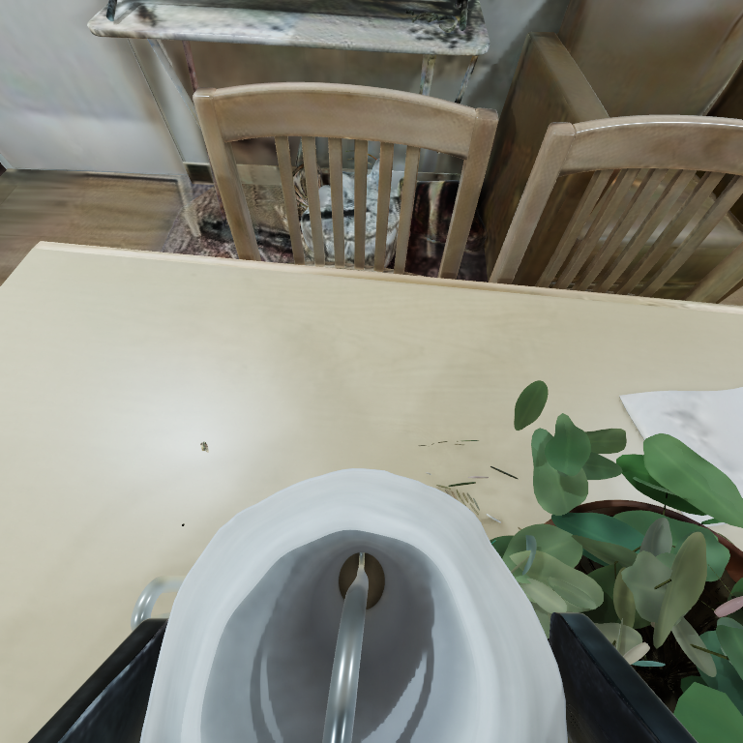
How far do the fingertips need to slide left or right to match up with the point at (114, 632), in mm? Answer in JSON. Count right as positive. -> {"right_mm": -213}
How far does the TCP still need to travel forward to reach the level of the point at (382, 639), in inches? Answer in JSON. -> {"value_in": 2.9}
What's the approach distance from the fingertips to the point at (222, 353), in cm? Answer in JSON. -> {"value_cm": 32.8}
